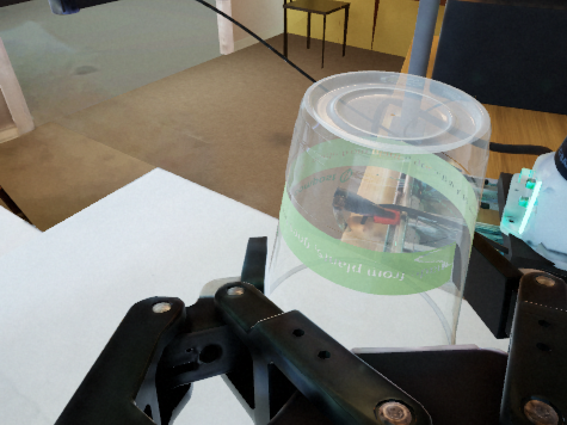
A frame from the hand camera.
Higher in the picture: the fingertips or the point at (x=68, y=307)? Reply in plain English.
The fingertips are higher in the picture.
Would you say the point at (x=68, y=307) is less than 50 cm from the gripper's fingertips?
Yes.
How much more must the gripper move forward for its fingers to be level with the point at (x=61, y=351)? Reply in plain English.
Only counting the approach direction, the point at (x=61, y=351) is forward of the fingertip plane by 5 cm.
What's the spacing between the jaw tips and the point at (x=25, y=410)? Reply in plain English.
The straight-line distance between the gripper tips and the point at (x=25, y=410) is 18 cm.
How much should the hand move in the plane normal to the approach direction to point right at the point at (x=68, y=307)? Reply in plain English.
The sideways and vertical offset from the gripper's axis to the point at (x=68, y=307) is 16 cm left and 7 cm down.
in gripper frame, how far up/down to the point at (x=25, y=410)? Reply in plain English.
The gripper's vertical error to the point at (x=25, y=410), expressed in its own frame, is 9 cm down.
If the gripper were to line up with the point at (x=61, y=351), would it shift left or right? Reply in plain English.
Compared with the jaws, the point at (x=61, y=351) is off to the left.
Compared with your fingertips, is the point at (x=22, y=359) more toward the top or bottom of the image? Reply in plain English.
The point at (x=22, y=359) is closer to the bottom edge than the fingertips.
